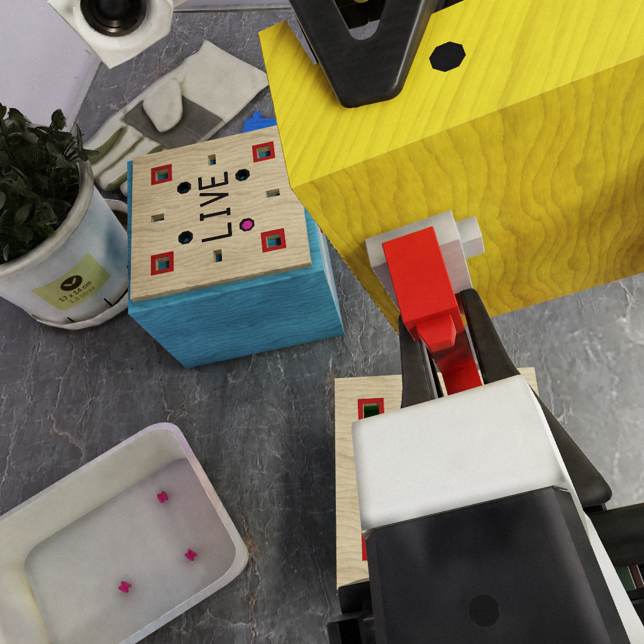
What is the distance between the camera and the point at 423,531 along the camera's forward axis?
0.082 metres

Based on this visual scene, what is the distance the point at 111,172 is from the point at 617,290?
1.905 ft

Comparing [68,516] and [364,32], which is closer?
[68,516]

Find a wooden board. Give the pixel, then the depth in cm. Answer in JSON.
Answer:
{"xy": [224, 233], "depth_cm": 49.0}

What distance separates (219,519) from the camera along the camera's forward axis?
0.523 meters

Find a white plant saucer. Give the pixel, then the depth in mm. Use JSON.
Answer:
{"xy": [114, 311], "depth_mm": 628}

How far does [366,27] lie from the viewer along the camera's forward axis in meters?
0.765

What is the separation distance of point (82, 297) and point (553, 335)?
0.468m

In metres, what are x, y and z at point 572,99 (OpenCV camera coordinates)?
(0.056, -0.050, 0.130)

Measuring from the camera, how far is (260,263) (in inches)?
18.57

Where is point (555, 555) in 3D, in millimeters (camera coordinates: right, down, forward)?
(29, 30, 74)

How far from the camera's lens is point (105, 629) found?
499 millimetres

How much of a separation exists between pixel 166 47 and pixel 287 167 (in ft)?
2.582

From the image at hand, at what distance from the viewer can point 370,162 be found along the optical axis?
0.137 metres

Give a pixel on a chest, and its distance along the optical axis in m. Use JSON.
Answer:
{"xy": [221, 336], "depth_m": 0.544}

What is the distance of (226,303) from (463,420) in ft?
1.351

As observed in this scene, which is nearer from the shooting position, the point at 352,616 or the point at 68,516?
the point at 352,616

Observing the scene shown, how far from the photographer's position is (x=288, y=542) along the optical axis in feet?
1.669

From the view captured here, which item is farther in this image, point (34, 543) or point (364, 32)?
point (364, 32)

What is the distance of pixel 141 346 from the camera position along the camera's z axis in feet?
2.027
